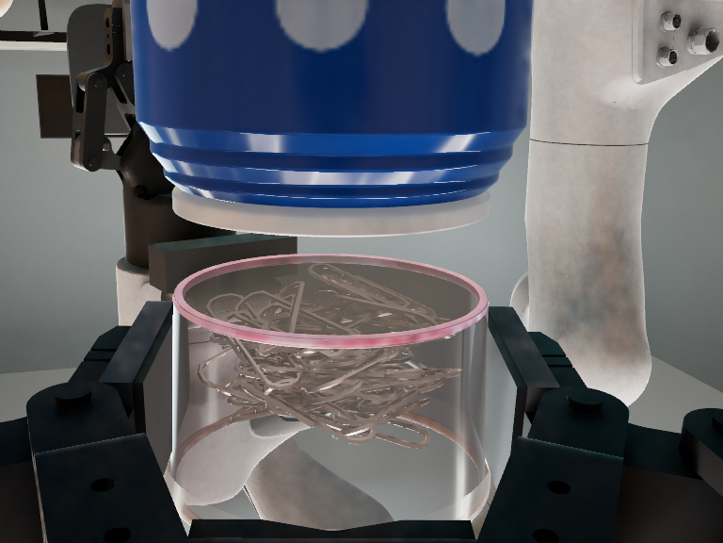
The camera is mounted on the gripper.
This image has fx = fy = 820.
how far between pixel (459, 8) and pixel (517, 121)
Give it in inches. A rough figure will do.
roughly 1 inch
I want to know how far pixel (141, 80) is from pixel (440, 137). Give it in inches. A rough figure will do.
roughly 2 inches
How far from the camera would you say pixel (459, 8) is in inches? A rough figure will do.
roughly 4 inches
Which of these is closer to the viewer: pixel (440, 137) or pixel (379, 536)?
pixel (379, 536)
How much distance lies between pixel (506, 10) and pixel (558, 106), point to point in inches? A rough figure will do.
roughly 26 inches
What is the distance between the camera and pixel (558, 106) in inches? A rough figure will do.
roughly 29 inches
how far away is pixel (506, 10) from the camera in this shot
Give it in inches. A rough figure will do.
roughly 5 inches
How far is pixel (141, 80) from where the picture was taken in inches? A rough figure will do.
roughly 5 inches
